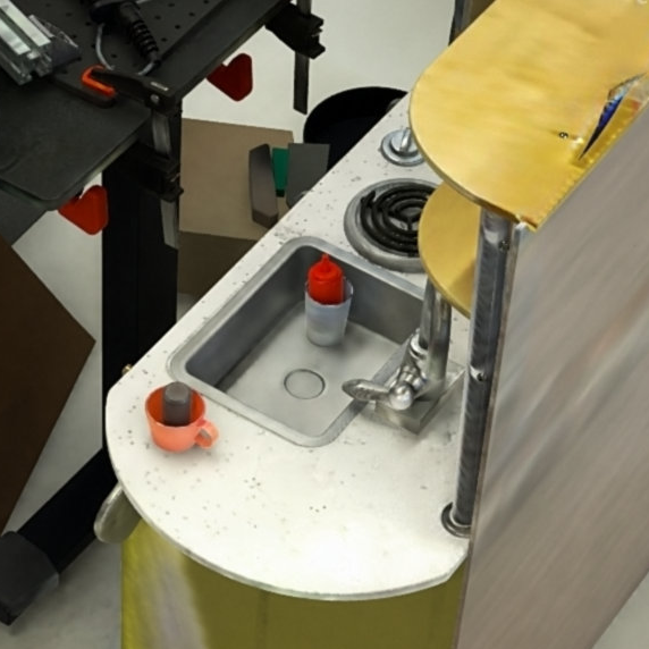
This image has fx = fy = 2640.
I'm checking: the orange container at <185, 435> further than 5 metres from the camera? Reply YES or NO.

NO

How far away does the tap lever at <396, 397> sit from the point where this was shot? A rough figure will do. Use a full sentence.

The camera depth at the tap lever at <396, 397> is 2.5 metres.

what depth is the faucet at <437, 330> at
A rough figure will do. Use a full sentence.

The camera sees the faucet at <437, 330> at a depth of 2.4 metres.

From the camera's point of view, which is nearer: pixel <573, 119> or pixel <156, 538>? Use a full sentence.

Between pixel <573, 119> and pixel <156, 538>, the one that comes first in depth is pixel <573, 119>.

How far does the faucet at <437, 330> sit from the orange container at <185, 435>? A rough figure will do. Use a full sentence.

Taking depth into account, the orange container at <185, 435> and the faucet at <437, 330> are 0.3 metres apart.

Does the gap between the lens and the cup at <329, 325> exceed 1 metre? Reply YES or NO.

YES

Measure the straight-line distance from the cup at <329, 325> to the tap lever at <396, 397>. A rough figure will do. Use a full sentence.

The 3D distance between the cup at <329, 325> and the tap lever at <396, 397> comes to 0.2 metres.

How much more distant than pixel <623, 117> is pixel <342, 363>? A rough figure will do. Use a full sentence.

Pixel <342, 363> is farther from the camera than pixel <623, 117> by 0.4 metres.

